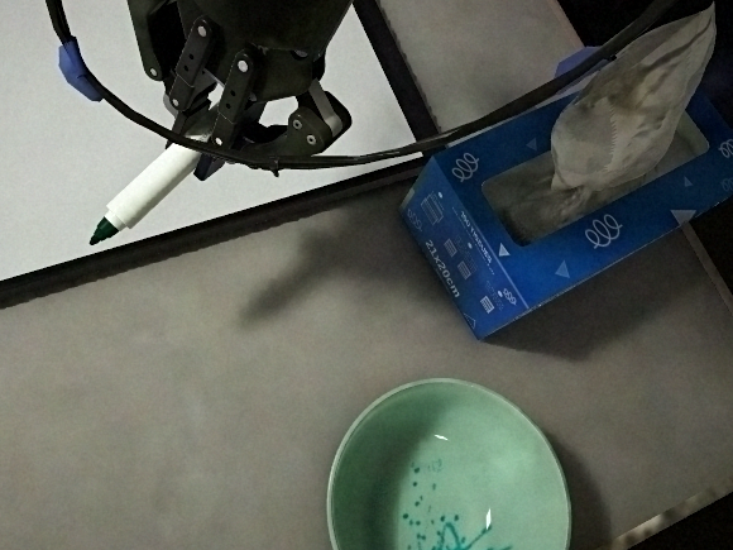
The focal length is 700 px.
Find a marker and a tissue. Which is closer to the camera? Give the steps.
Marker: at (144, 189), depth ≈ 38.6 cm
Tissue: at (612, 137), depth ≈ 44.5 cm
Depths: 38.6 < 44.5
Answer: marker
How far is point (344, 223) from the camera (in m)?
0.543
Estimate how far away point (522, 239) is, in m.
0.488
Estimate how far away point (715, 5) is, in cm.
72.3
